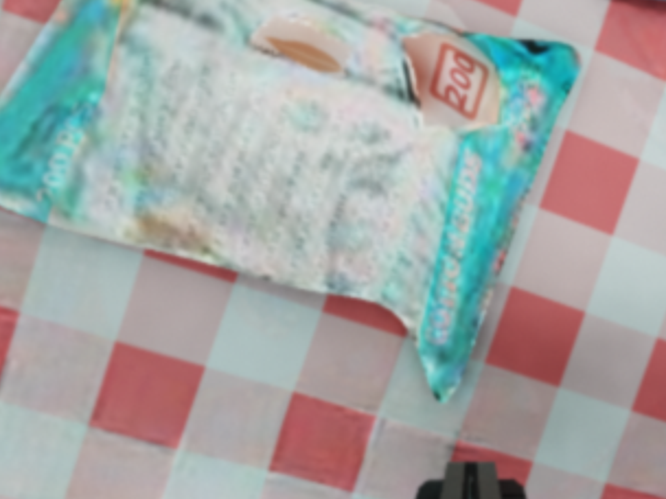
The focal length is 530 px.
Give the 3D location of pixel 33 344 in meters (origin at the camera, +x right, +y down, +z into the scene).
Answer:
(-0.123, 0.044, 0.273)

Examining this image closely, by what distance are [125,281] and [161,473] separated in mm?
89

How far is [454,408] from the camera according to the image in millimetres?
245

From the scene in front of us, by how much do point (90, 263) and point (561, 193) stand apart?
215 mm

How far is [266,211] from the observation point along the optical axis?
0.755 feet

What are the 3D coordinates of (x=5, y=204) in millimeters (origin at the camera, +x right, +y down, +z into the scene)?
(-125, -16, 265)

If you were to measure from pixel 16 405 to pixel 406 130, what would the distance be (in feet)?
0.684

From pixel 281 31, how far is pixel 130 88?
0.063 metres

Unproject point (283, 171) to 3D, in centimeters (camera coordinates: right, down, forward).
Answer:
(-1.5, -2.9, 22.6)

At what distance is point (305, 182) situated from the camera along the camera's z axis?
224 millimetres

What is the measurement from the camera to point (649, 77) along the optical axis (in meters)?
0.237

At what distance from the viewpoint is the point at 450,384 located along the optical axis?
0.237 meters

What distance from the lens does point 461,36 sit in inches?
9.00

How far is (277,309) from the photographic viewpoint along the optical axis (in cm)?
25.9

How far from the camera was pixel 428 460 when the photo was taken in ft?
0.808

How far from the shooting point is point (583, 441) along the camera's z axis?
0.235m

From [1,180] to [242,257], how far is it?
0.326 feet

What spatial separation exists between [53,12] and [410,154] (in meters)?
0.165
